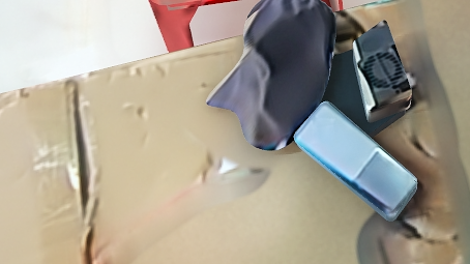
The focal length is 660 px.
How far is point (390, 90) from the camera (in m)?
0.652
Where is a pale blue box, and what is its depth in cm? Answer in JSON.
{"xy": [344, 141], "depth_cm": 65.1}
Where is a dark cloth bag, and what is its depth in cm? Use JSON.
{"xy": [277, 29], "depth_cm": 67.0}
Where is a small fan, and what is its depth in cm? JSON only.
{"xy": [372, 61], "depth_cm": 66.3}
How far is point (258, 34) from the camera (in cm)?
68.6
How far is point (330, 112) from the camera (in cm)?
65.7
